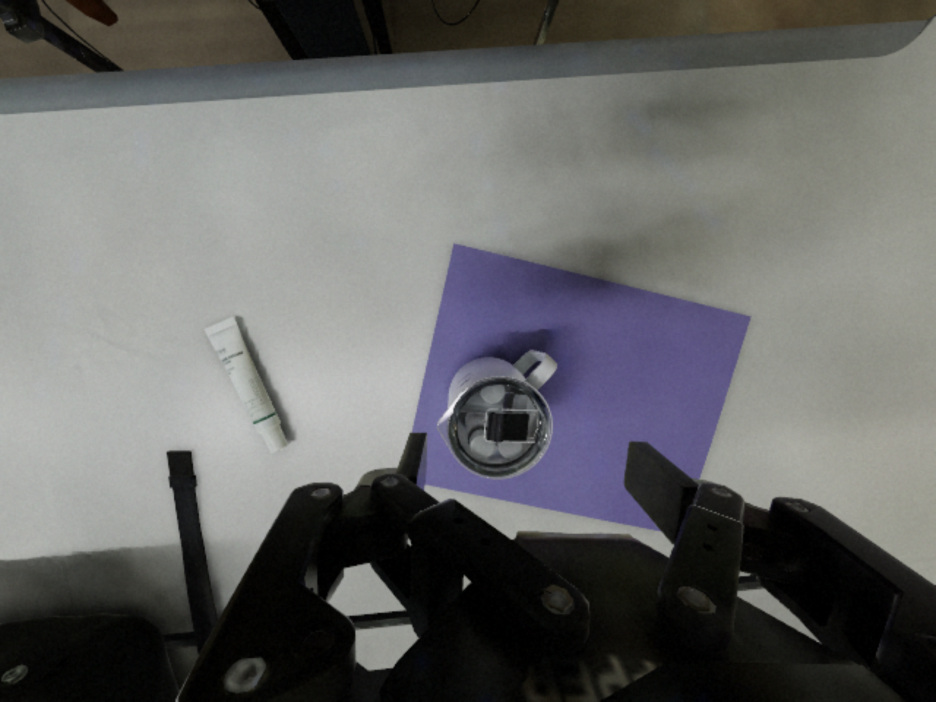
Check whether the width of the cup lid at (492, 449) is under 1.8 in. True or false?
false
